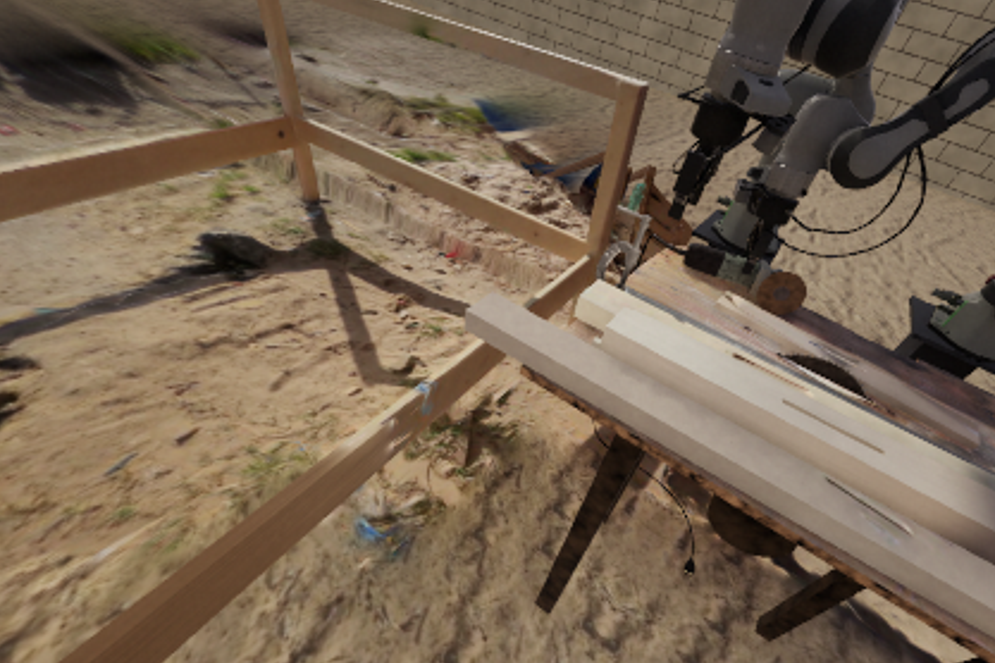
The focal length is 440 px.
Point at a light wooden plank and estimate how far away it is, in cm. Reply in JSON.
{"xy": [993, 523], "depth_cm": 56.8}
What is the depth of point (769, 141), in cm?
58.5
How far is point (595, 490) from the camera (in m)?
0.828
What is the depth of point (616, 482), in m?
0.784
